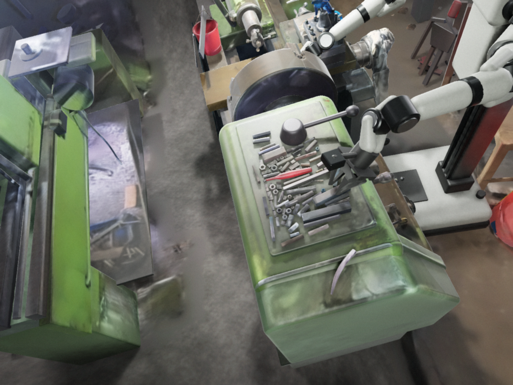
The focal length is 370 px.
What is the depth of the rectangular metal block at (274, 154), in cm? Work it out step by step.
True size ≈ 6.8 cm
Edges: (262, 159), (285, 150)
Apparent size = √((285 − 262)² + (159 − 150)²) = 25 px
Depth = focal length × true size ÷ apparent size = 370 × 6.8 ÷ 25 = 100.6 cm
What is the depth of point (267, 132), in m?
1.094
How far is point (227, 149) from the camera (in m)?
1.127
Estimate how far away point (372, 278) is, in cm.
85.8
